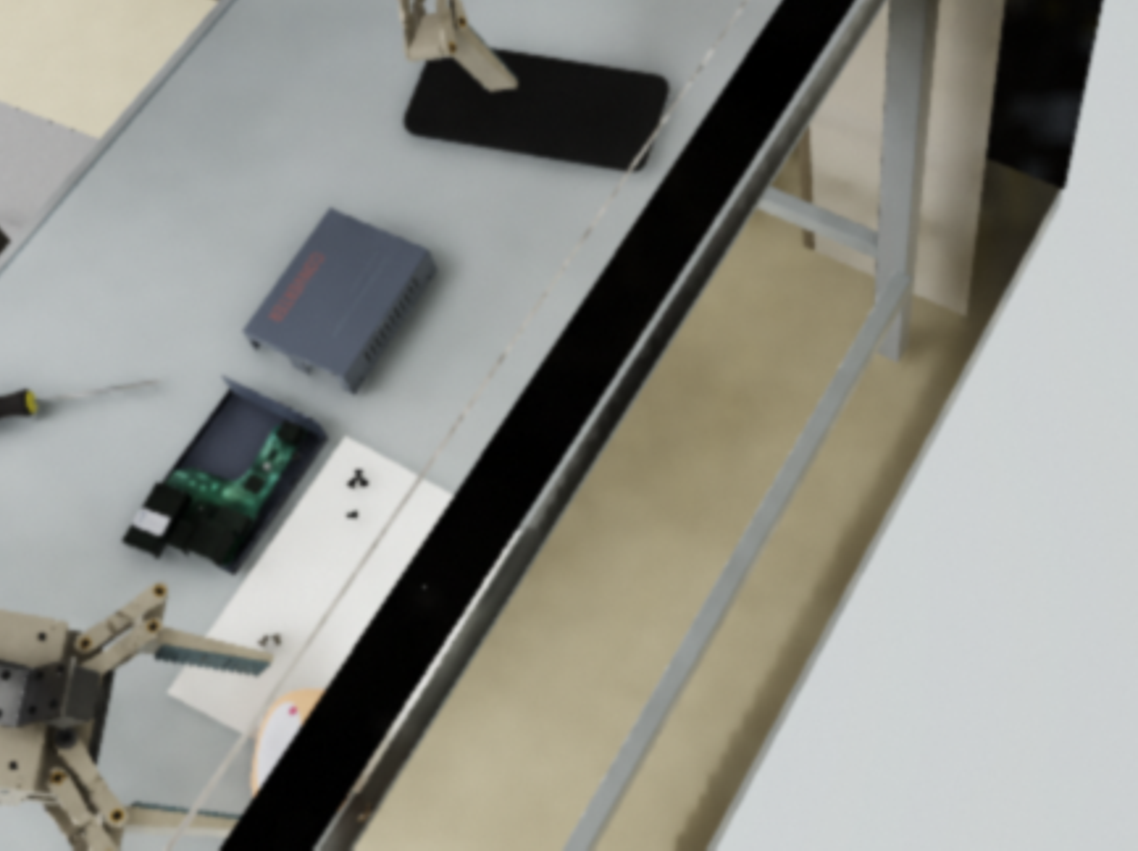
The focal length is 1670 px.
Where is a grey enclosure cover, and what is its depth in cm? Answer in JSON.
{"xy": [340, 292], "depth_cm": 99.9}
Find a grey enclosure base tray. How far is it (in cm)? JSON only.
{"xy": [227, 439], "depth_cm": 98.3}
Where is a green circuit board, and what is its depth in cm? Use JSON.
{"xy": [182, 505], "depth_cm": 95.1}
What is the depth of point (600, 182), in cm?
105.7
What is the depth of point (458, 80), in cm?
109.1
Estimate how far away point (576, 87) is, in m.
1.08
